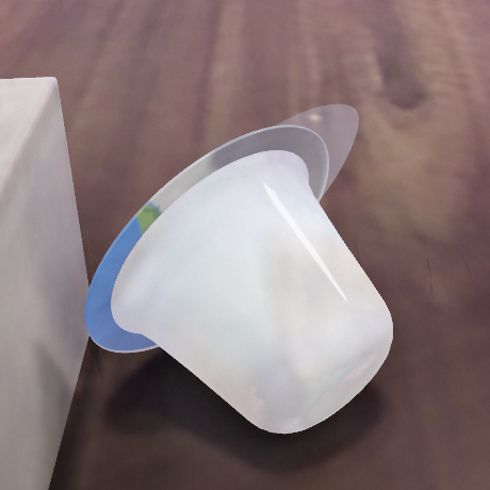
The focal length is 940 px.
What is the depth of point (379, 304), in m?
0.14
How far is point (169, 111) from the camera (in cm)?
26.2
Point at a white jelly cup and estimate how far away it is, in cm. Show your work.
Position in the image: (248, 215)
Opposite edges: (210, 151), (255, 425)
Size in the image = sqrt((255 - 210)^2 + (425 - 151)^2) = 278 px
Actual size ≈ 4.1 cm
Depth = focal length * actual size / size in the image = 940 * 4.1 / 278 = 13.9 cm
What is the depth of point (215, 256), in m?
0.14
